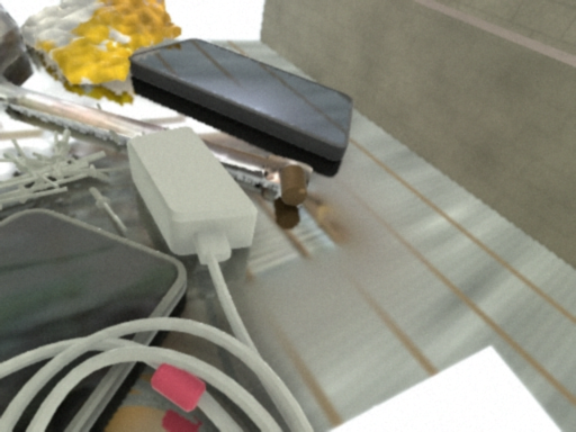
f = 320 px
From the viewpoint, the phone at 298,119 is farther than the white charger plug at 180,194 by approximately 9.2 cm.
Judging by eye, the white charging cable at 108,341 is 9.2 cm from the camera.
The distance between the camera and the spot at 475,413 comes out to 11.5 cm.
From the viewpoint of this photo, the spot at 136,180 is 15.2 cm away.
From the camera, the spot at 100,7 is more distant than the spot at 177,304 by 13.5 cm.
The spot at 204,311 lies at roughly 12.2 cm from the camera.
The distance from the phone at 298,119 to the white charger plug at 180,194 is 11.9 cm.
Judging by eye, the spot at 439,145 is 26.3 cm from the camera.
